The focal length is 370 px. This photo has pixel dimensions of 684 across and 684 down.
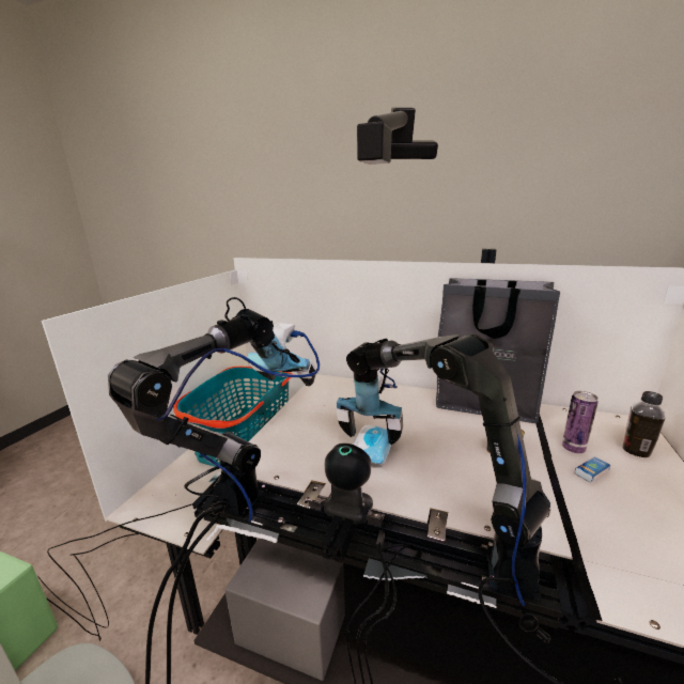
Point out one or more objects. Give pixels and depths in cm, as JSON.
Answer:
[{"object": "blue box", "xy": [590, 467], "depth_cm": 86.4}, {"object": "round black gadget", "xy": [347, 479], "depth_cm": 71.5}, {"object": "teal basket", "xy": [264, 404], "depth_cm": 116.3}, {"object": "slim purple drink can", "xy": [586, 409], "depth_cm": 89.8}]

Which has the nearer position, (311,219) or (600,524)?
(600,524)

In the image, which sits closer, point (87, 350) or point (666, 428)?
point (87, 350)

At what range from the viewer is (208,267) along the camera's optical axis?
247.5cm

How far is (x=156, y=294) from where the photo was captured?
106.1 cm

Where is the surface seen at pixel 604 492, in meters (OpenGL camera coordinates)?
(0.588, -0.337, -0.819)

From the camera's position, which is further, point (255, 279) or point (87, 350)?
point (255, 279)

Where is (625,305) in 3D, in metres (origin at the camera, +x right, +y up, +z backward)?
(0.793, 0.103, -1.021)

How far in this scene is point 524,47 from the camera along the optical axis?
156.0cm

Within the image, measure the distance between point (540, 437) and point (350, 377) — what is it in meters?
0.659

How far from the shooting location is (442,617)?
2.318 feet

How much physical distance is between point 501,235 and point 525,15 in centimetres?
88.5

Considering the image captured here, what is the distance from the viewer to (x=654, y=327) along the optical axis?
1.016 meters

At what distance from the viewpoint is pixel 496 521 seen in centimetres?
60.4

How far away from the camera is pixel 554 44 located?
5.005ft

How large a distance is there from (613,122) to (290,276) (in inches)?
59.79

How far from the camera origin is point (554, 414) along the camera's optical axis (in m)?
1.128

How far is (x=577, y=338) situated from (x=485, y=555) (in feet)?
2.365
